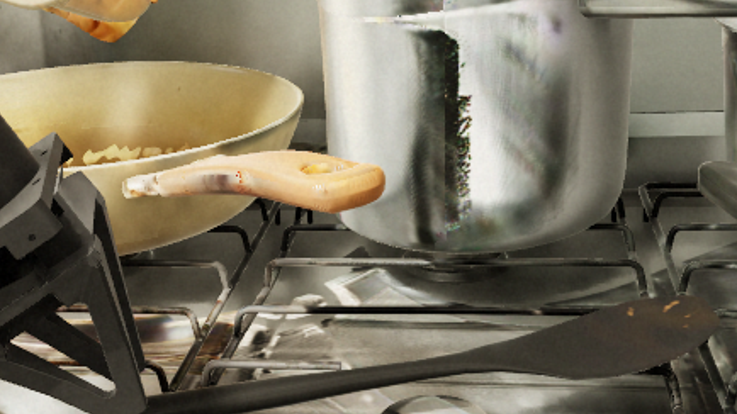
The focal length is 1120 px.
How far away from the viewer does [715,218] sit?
32.30 inches

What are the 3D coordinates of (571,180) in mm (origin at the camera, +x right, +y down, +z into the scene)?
(116, -15, 654)

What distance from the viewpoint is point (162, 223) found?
659mm

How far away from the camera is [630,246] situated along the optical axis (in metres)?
0.709

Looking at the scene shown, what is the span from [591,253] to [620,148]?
3.99 inches

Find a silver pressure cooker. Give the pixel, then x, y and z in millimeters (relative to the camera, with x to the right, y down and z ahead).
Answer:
[433, 104], at (36, -57, 625)

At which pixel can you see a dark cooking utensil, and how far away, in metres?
(578,353), 0.524 metres

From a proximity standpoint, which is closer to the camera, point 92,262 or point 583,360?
point 92,262

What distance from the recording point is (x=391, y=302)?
2.296 feet

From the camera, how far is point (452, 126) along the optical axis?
0.626 metres

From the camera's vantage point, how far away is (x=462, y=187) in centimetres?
63.6

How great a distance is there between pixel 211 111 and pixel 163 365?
28.6 cm

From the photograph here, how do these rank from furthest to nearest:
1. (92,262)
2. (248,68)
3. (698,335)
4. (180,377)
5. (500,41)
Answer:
1. (248,68)
2. (500,41)
3. (180,377)
4. (698,335)
5. (92,262)

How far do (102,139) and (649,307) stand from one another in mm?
485

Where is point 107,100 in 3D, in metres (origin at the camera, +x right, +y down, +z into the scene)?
(-0.208, -0.085, 0.883)

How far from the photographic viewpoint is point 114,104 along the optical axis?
88.3 centimetres

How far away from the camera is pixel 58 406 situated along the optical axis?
1.928 ft

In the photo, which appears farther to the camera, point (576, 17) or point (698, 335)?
point (576, 17)

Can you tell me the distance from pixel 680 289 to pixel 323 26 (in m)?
0.260
